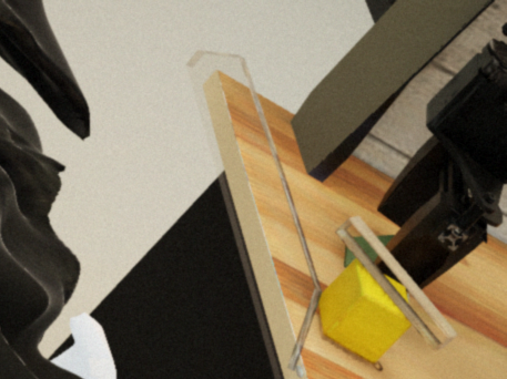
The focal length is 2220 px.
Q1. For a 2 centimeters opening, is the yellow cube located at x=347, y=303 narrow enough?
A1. no

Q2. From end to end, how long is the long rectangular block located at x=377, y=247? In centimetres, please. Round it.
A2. 7

